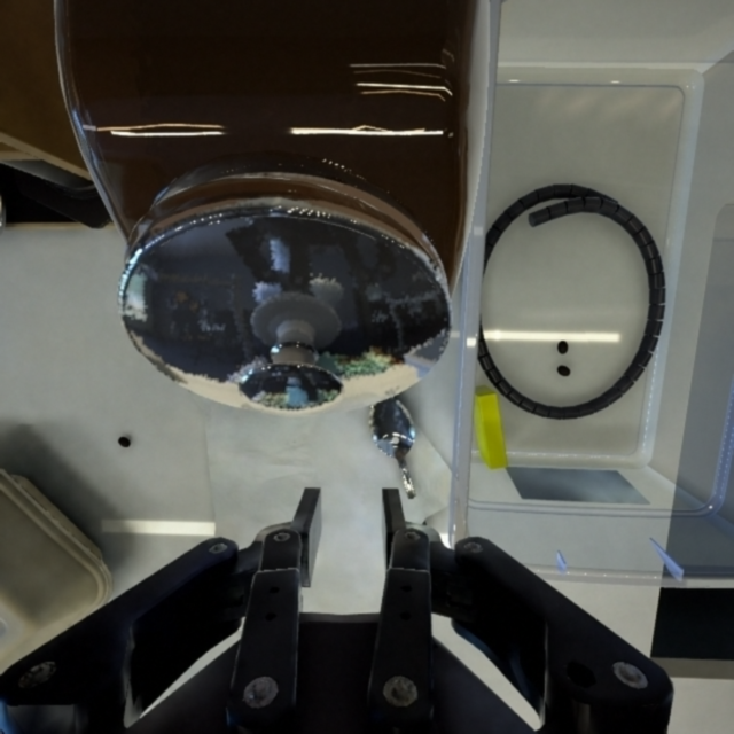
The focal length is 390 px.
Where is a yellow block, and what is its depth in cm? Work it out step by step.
Location: (482, 414)
Edges: (482, 385), (495, 468)
Apparent span = √((495 − 482)² + (468 − 385)²) = 84 px
Physical span ≈ 6.3 cm
Depth = focal length × physical span / apparent span = 390 × 6.3 / 84 = 29.2 cm
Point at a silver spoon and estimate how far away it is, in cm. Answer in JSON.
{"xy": [382, 422], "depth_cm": 31.7}
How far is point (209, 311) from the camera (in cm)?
13.5
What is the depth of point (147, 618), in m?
0.097
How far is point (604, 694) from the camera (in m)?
0.074
